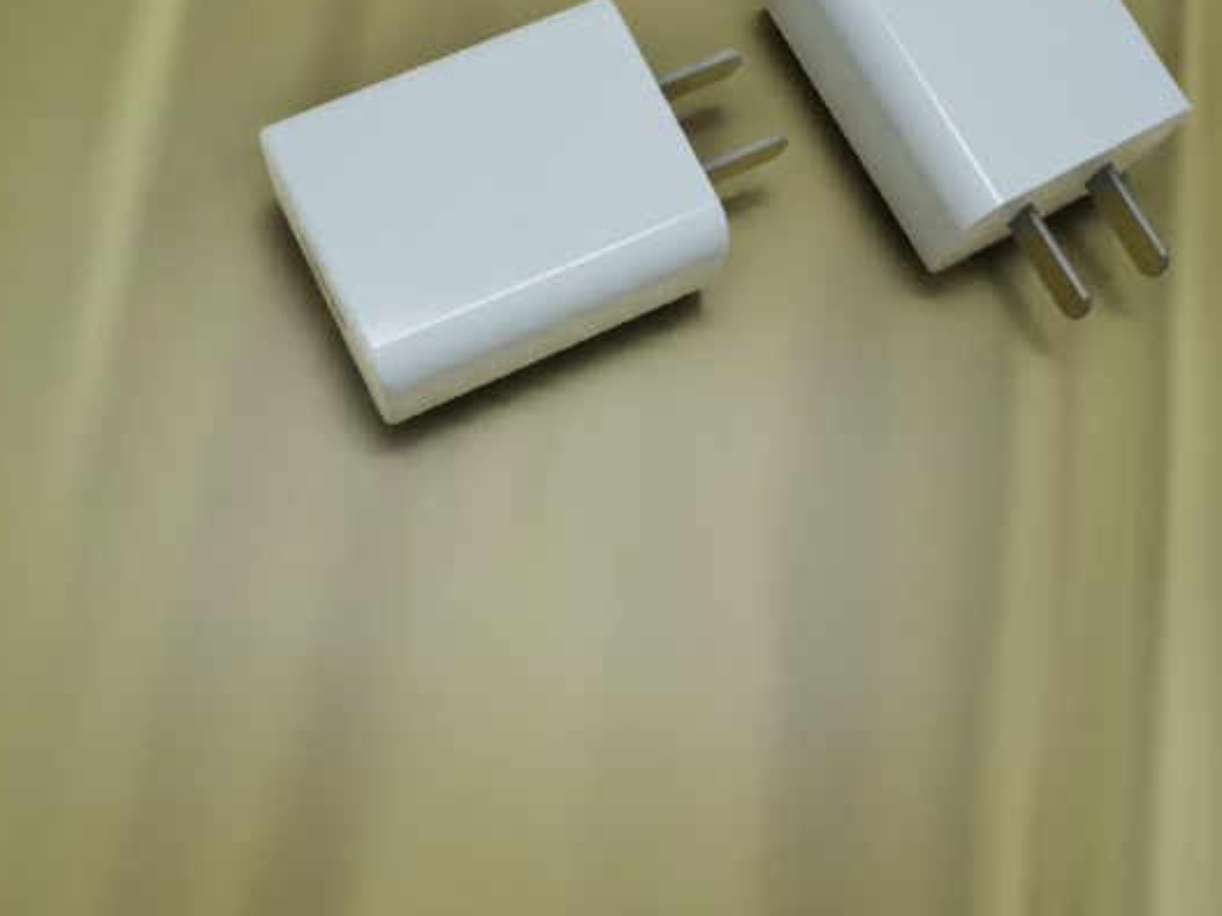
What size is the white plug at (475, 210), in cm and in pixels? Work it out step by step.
Actual span ≈ 4.7 cm
Opposite edges: (317, 281), (676, 122)
Span in the image = √((676 − 317)² + (281 − 122)²) = 393 px
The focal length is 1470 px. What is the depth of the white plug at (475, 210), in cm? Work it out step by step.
Distance from the camera = focal length × actual span / span in the image = 1470 × 4.7 / 393 = 17.6 cm
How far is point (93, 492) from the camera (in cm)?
18.0
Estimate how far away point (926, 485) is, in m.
0.193
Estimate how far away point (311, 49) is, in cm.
19.7
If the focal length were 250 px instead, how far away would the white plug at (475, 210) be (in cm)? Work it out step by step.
Distance from the camera = focal length × actual span / span in the image = 250 × 4.7 / 393 = 3.0 cm
